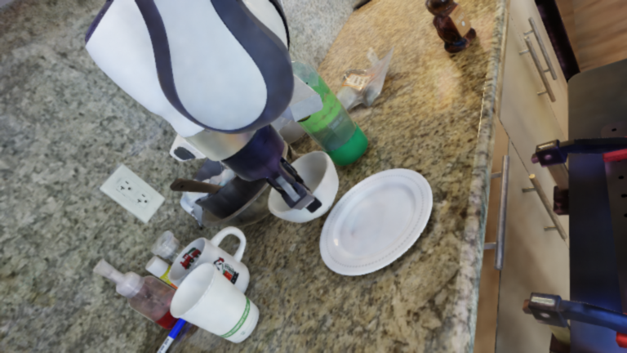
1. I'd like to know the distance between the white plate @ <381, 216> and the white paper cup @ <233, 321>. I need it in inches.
10.3 inches.
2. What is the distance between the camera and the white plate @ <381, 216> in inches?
21.3 inches.
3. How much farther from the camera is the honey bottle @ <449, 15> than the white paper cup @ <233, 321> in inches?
6.0 inches.
